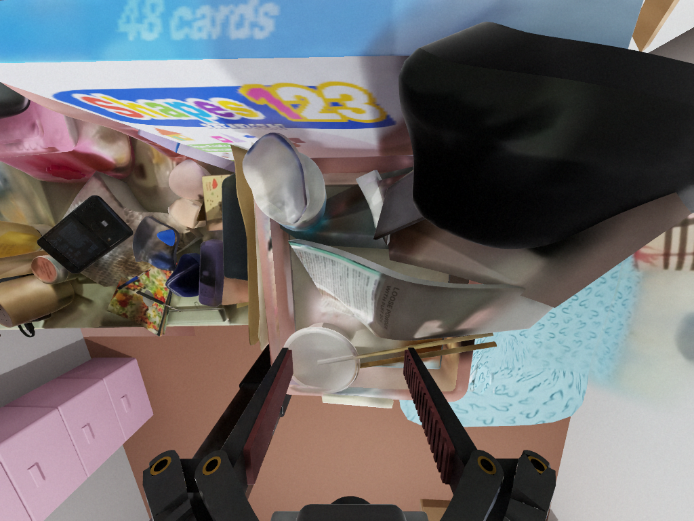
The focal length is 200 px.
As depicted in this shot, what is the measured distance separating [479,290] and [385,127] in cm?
12.7

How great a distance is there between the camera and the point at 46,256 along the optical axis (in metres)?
0.34

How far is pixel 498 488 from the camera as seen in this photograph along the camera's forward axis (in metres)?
0.07

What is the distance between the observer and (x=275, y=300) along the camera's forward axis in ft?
0.69

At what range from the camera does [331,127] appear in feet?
0.45

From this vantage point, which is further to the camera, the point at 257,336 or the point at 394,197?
the point at 257,336

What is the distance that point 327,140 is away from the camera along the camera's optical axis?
163 mm

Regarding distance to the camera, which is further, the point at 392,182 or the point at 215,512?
the point at 392,182

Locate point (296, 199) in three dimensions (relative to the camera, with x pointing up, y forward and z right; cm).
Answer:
(4.2, 14.2, -3.5)

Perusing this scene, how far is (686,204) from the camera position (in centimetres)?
9.7

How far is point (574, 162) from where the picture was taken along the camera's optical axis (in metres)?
0.07

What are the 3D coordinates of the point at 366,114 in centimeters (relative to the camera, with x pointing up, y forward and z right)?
(8.3, 11.6, 1.1)

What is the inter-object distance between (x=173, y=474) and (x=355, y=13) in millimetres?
178

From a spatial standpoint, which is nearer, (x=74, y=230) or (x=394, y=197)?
(x=394, y=197)

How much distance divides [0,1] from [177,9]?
0.08 meters

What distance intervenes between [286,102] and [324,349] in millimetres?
205

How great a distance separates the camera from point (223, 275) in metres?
0.34
